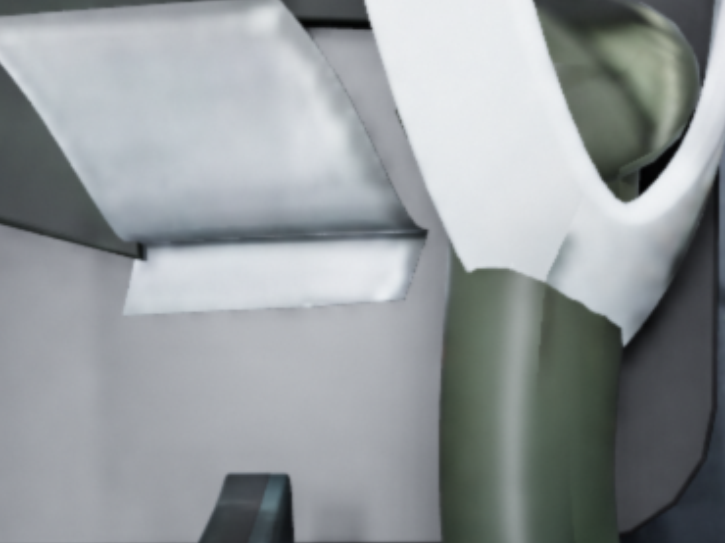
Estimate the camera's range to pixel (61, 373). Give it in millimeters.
approximately 198 millimeters
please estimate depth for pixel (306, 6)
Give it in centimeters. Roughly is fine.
approximately 19 centimeters
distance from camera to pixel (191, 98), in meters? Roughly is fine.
approximately 0.18 meters
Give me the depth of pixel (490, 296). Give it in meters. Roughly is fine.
approximately 0.17 meters
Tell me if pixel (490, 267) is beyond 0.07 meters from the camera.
yep
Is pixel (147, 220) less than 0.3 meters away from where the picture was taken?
yep
